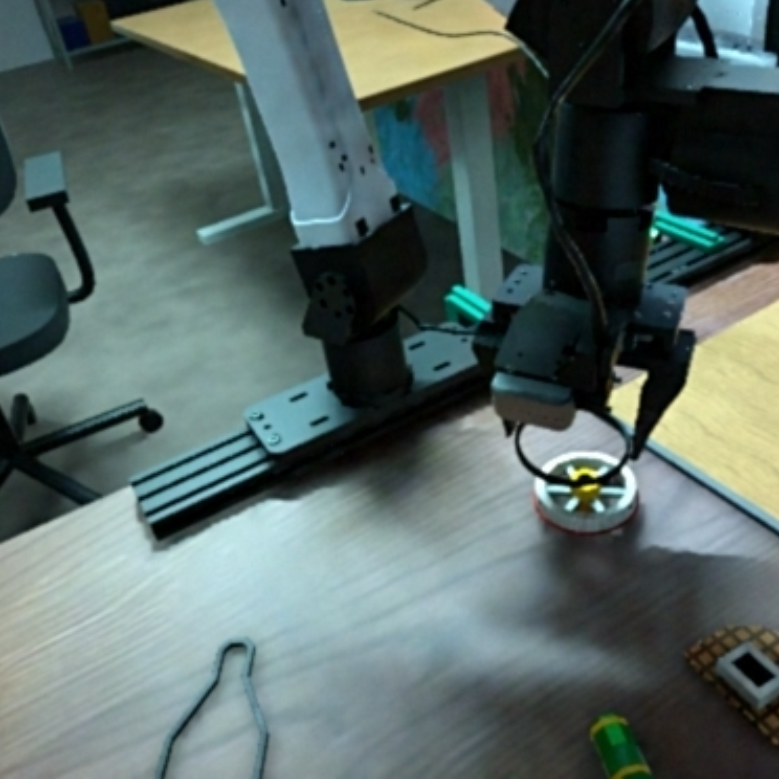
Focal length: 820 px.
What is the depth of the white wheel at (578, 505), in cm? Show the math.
True span ≈ 6.6 cm
Edge pixels: (536, 510), (638, 498)
Span in the image = √((638 - 536)² + (510 - 498)²) = 103 px
Distance = focal length × true span / span in the image = 820 × 6.6 / 103 = 52.5 cm
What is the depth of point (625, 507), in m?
0.523
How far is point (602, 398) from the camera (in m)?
0.403
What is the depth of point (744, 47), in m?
0.809
